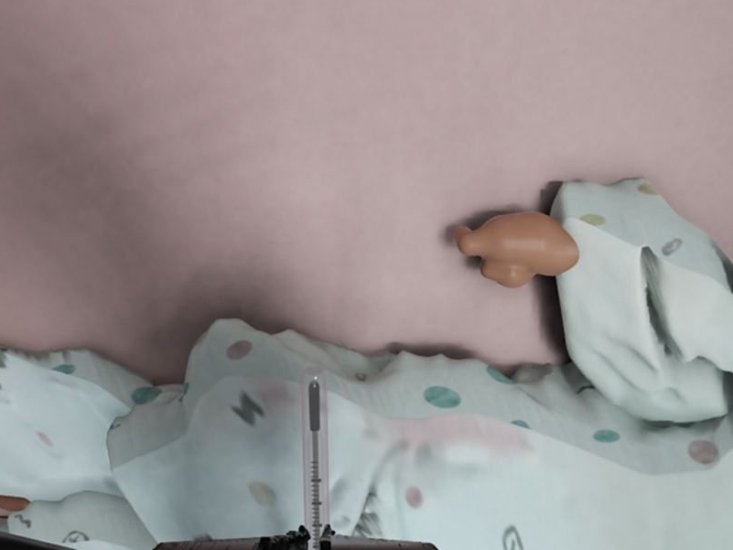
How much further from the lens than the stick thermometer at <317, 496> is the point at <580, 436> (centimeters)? 8.0
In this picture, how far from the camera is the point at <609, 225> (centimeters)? 21.8
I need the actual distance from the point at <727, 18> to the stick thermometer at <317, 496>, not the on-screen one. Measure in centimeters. 25.2
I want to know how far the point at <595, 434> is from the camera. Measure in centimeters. 22.6
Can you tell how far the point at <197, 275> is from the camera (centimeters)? 24.7
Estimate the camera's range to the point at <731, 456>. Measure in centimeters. 21.6
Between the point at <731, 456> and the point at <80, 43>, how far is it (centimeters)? 32.0
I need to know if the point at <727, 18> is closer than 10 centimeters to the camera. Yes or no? no
